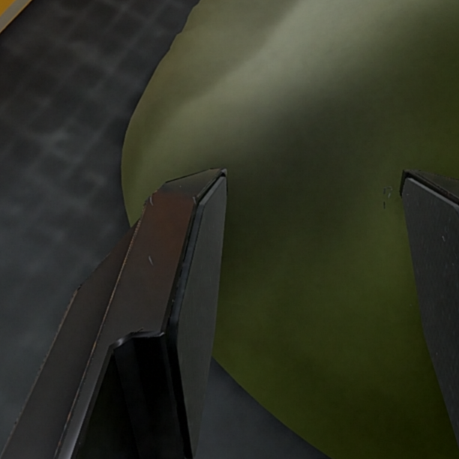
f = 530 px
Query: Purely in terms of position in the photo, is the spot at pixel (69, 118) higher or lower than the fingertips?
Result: higher
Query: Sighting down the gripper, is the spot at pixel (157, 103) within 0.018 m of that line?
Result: nope
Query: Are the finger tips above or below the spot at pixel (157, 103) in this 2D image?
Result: below
